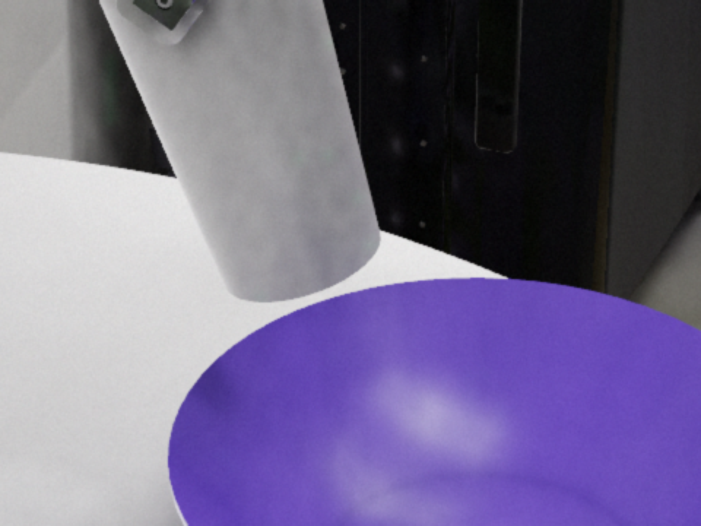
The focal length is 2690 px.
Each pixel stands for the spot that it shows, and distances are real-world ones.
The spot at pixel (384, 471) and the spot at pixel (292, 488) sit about 1.5 inches from each other.
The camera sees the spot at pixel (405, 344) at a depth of 36.2 inches.
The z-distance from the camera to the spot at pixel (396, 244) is 41.2 inches.
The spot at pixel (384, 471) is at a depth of 35.7 inches.
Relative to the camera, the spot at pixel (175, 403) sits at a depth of 37.6 inches.
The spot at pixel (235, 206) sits 31.9 inches from the camera.
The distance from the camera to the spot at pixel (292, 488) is 34.7 inches.
